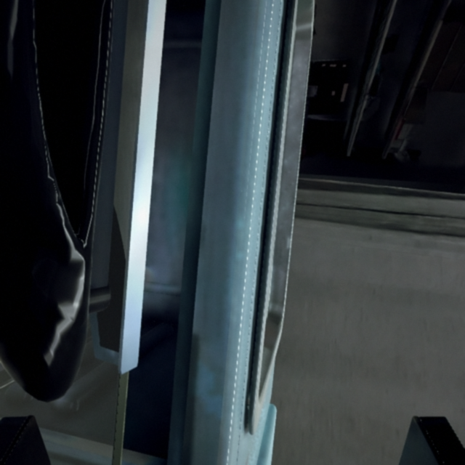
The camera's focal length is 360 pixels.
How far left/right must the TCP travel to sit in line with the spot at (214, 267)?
left: 0.003 m
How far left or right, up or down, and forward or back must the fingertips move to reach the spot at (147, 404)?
left: 0.035 m, then down: 0.055 m, then forward: 0.044 m
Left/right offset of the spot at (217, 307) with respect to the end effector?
left: 0.002 m
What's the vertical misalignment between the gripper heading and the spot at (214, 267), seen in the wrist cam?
up: 0.026 m
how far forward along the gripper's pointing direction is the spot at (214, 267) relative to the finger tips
approx. 0.024 m
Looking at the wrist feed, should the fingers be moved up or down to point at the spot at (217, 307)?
up
